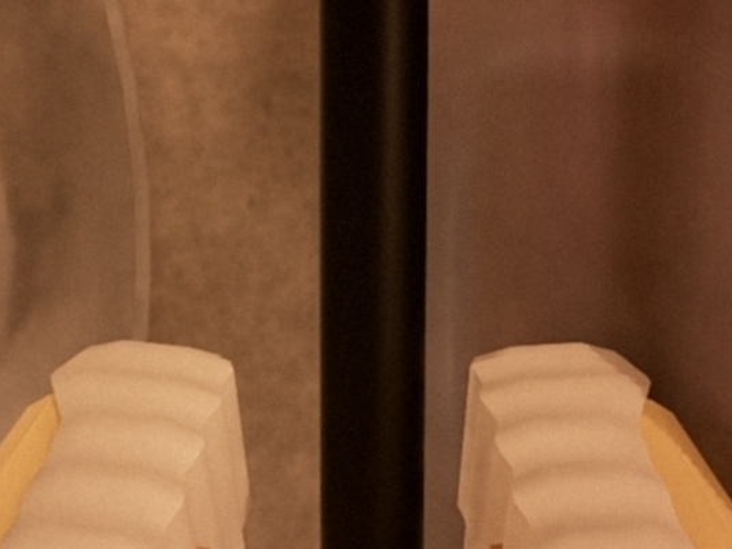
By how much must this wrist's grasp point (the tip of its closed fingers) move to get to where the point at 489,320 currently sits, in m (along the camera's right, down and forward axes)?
(0.020, -0.002, 0.049)

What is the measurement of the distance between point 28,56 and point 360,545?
1.468ft

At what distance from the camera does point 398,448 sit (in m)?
0.094

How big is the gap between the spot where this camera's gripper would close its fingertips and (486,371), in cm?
1.7

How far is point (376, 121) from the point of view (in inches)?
3.55

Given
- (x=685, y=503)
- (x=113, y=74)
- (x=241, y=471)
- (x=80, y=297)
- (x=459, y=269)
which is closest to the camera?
(x=685, y=503)

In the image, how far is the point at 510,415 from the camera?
0.298 ft

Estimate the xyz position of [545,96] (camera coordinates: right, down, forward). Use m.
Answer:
(0.023, -0.023, 0.134)

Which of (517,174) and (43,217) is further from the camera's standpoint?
(43,217)

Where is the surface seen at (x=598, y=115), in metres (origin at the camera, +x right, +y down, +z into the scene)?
(0.026, -0.018, 0.119)

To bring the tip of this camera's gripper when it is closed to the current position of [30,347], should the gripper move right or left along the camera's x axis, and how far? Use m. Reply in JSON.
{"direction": "left", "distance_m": 0.156}

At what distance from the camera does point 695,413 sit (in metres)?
0.099

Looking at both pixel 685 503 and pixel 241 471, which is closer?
pixel 685 503

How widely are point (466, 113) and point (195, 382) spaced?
0.087 metres

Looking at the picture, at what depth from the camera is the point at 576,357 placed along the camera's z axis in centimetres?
9.8

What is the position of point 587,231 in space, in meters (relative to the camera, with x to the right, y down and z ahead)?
(0.026, -0.005, 0.123)

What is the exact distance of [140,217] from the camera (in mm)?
637

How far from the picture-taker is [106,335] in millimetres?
557

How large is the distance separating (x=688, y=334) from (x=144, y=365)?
0.051 meters

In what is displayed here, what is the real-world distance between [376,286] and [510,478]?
20mm

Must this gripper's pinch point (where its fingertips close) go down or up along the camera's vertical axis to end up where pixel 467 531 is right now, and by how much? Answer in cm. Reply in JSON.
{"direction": "down", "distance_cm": 1.7}

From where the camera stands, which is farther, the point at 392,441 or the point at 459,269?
the point at 459,269

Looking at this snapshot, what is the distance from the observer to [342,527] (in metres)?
0.095

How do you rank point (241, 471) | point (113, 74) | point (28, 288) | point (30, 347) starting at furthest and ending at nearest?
1. point (113, 74)
2. point (30, 347)
3. point (28, 288)
4. point (241, 471)

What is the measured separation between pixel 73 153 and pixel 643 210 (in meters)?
0.444

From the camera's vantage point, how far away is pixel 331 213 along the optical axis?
0.093m
